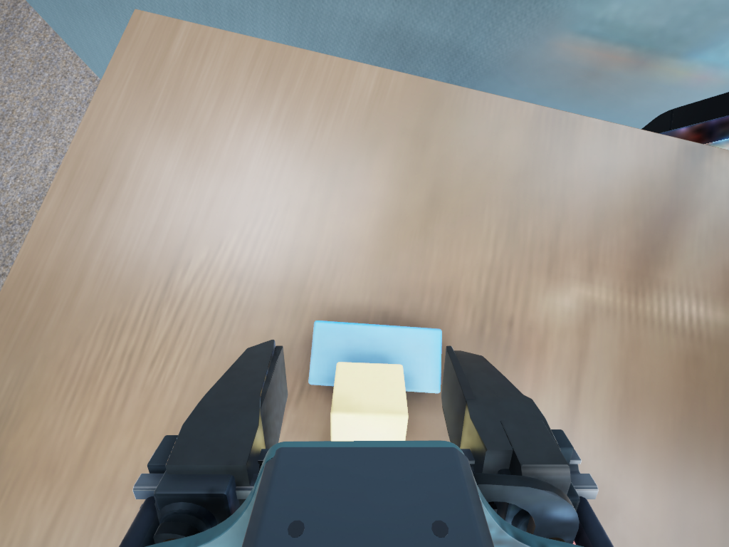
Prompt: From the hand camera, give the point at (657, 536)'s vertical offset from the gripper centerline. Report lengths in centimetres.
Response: down by 11.4 cm

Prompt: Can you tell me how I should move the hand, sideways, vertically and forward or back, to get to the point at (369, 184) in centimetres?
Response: right by 0.3 cm, up by 4.0 cm and forward by 12.8 cm

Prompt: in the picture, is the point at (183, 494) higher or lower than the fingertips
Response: lower

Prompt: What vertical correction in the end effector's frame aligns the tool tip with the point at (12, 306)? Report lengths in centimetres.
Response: down by 1.8 cm

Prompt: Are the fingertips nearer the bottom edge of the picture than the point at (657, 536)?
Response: no

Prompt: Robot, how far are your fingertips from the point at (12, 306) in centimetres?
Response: 21.1 cm

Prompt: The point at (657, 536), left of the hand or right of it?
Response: right

